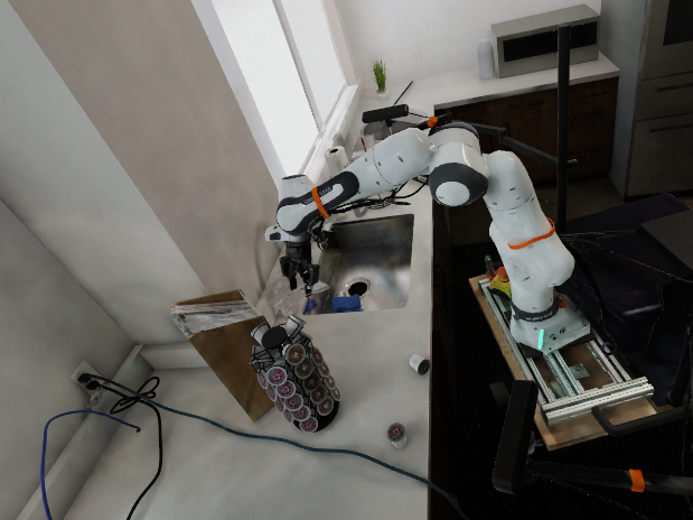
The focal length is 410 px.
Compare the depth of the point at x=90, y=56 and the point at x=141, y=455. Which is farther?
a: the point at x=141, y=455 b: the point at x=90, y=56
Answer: a
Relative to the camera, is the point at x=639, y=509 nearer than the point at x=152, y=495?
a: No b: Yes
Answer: a
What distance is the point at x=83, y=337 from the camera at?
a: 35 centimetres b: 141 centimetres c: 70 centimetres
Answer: b
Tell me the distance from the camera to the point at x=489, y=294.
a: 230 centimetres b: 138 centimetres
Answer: b
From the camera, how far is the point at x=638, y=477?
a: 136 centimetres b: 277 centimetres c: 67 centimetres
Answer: c
